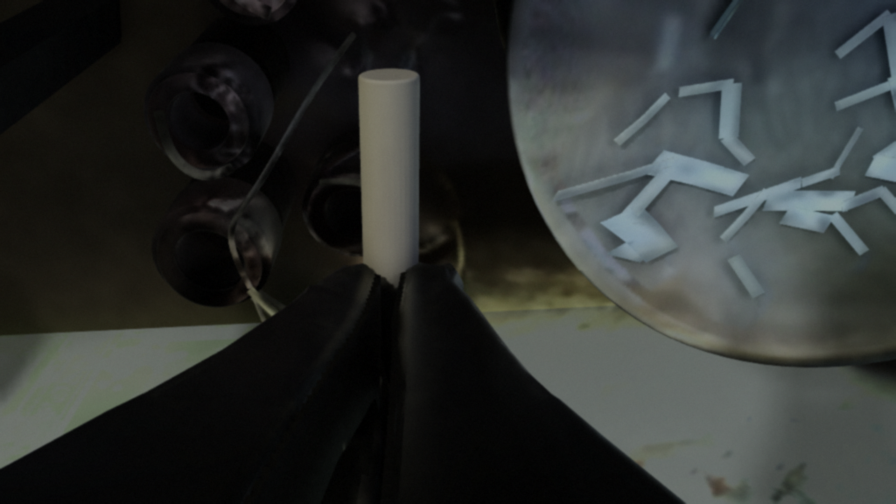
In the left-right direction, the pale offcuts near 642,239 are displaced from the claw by 8.6 cm to the right.
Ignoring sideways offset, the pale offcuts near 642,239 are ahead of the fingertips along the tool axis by 21.7 cm.
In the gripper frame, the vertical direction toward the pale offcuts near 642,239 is down.
